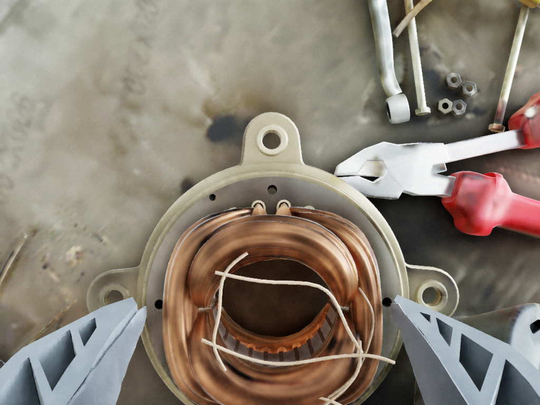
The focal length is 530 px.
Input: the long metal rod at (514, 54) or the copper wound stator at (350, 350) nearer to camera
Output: The copper wound stator.
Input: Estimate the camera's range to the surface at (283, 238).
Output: 16.1 cm.
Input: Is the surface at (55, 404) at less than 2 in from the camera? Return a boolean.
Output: False
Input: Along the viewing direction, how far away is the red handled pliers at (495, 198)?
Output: 21.1 cm.
